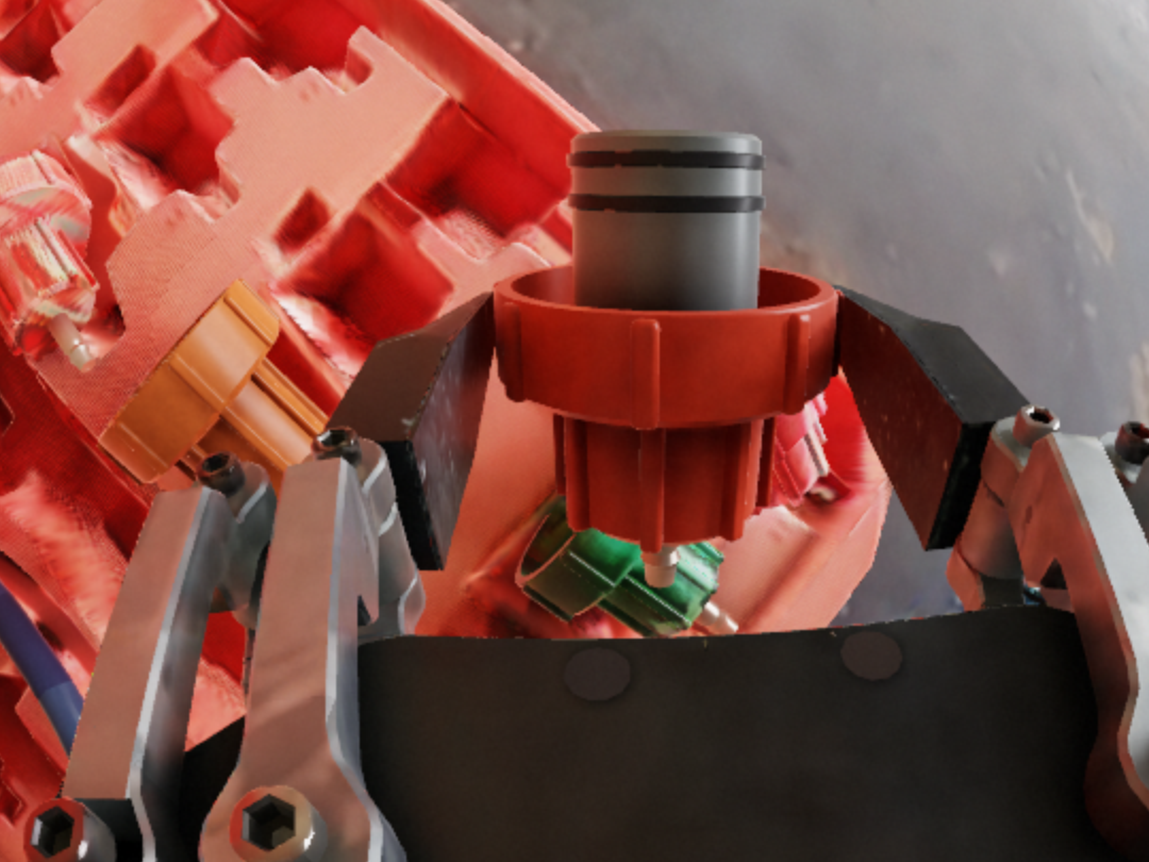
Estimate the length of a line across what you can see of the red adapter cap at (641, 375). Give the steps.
Actual size ≈ 7.0 cm
Opposite edges: (568, 512), (761, 152)
Apparent size = √((761 - 568)² + (512 - 152)²) = 408 px
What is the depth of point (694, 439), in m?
0.112
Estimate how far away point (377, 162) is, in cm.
21.1
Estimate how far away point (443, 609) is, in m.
0.197
